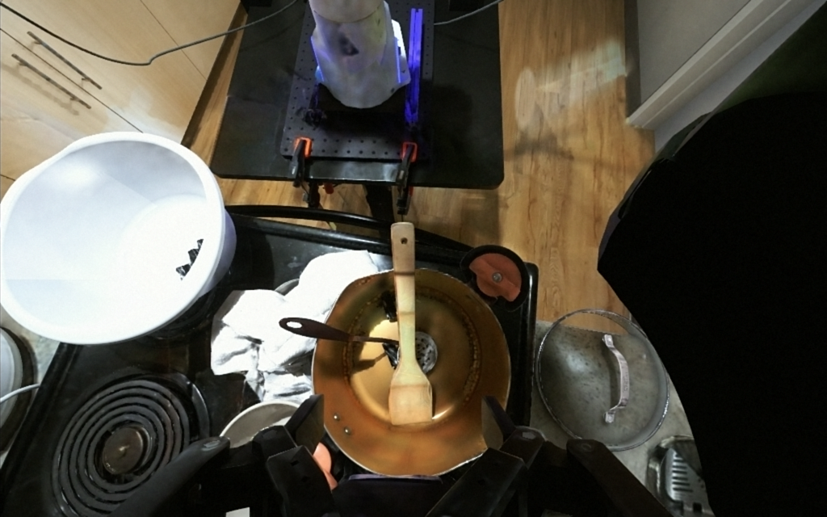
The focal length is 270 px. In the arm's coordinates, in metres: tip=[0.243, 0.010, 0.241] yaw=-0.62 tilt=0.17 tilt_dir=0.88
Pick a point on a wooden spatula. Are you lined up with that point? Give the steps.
Wooden spatula: pixel (412, 382)
Spot straight below the gripper: (407, 360)
Error right in the image ≈ 0.007 m
Error up in the image ≈ -0.032 m
Image right, in the arm's axes = (cos(yaw), sin(yaw)) = (cos(-0.62), sin(-0.62)) = (0.814, -0.581)
Image up, in the arm's axes = (-sin(yaw), cos(yaw)) = (0.581, 0.814)
Move = error right × image right + error up × image up = 0.007 × (0.814, -0.581) + (-0.032) × (0.581, 0.814) = (-0.013, -0.030) m
Target = tip + move = (0.243, 0.010) + (-0.013, -0.030) = (0.230, -0.020) m
Length of the move = √((-0.013)² + (-0.030)²) = 0.033 m
Lined up (within 0.02 m)? 0.033 ≥ 0.02, so no
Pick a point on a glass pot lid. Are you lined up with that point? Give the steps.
Glass pot lid: pixel (592, 346)
Spot straight below the gripper: (407, 360)
Error right in the image ≈ 0.314 m
Error up in the image ≈ 0.011 m
Image right, in the arm's axes = (cos(yaw), sin(yaw)) = (cos(-0.62), sin(-0.62)) = (0.814, -0.581)
Image up, in the arm's axes = (-sin(yaw), cos(yaw)) = (0.581, 0.814)
Move = error right × image right + error up × image up = 0.314 × (0.814, -0.581) + 0.011 × (0.581, 0.814) = (0.262, -0.173) m
Target = tip + move = (0.243, 0.010) + (0.262, -0.173) = (0.505, -0.163) m
Length of the move = √(0.262² + (-0.173)²) = 0.314 m
Lined up (within 0.02 m)? 0.314 ≥ 0.02, so no
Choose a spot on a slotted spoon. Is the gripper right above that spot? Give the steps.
Slotted spoon: pixel (317, 327)
Spot straight below the gripper: (407, 360)
Error right in the image ≈ -0.098 m
Error up in the image ≈ 0.042 m
Image right, in the arm's axes = (cos(yaw), sin(yaw)) = (cos(-0.62), sin(-0.62)) = (0.814, -0.581)
Image up, in the arm's axes = (-sin(yaw), cos(yaw)) = (0.581, 0.814)
Move = error right × image right + error up × image up = -0.098 × (0.814, -0.581) + 0.042 × (0.581, 0.814) = (-0.055, 0.091) m
Target = tip + move = (0.243, 0.010) + (-0.055, 0.091) = (0.188, 0.101) m
Length of the move = √((-0.055)² + 0.091²) = 0.106 m
Lined up (within 0.02 m)? 0.106 ≥ 0.02, so no
